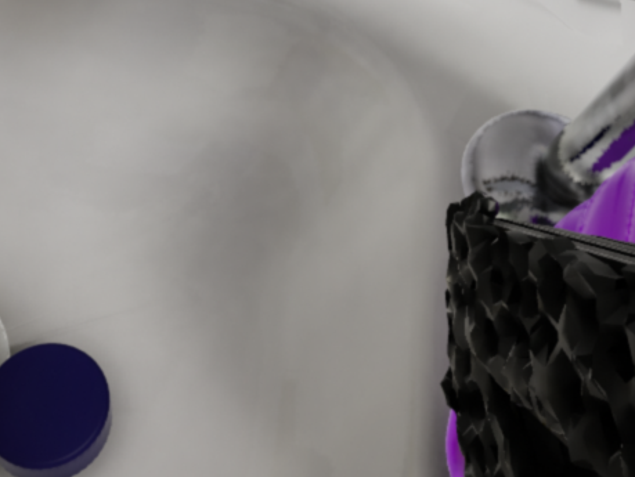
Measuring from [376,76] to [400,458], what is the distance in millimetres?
121

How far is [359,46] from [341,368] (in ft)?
0.343

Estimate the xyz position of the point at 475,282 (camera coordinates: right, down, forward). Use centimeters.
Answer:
(1.4, 0.4, 7.6)

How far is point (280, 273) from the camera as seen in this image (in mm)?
304

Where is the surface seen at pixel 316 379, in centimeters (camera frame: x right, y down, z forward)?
(-0.1, 4.4, 27.1)

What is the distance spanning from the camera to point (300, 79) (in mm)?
289

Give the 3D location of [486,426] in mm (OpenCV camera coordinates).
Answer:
(14, 16, 73)

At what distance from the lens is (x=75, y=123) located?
30.1 centimetres

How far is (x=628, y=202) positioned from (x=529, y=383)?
111 millimetres

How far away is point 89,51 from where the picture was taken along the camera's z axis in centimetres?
28.5

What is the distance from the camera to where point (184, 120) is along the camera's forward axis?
12.00 inches

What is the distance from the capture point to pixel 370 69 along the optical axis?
272 millimetres

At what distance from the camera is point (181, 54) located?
0.286 meters

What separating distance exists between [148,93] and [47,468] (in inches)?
5.17

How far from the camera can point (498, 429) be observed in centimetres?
7.0

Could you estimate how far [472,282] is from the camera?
77 millimetres

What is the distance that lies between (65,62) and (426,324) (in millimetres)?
159
